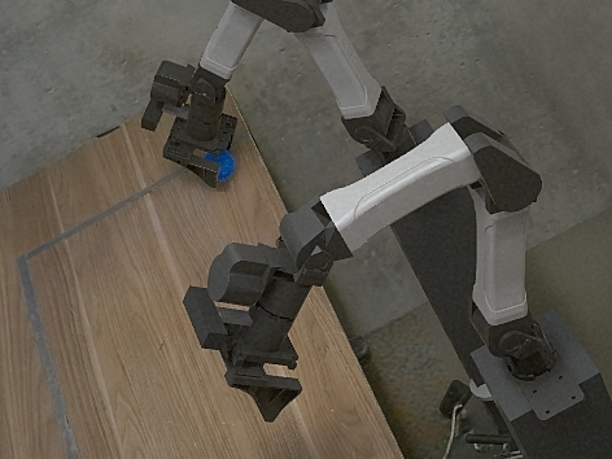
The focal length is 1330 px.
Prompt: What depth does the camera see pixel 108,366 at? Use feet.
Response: 7.2 ft

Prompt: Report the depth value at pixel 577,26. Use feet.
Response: 9.2 ft

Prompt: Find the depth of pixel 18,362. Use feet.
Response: 7.5 ft

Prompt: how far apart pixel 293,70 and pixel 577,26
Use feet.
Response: 2.0 ft

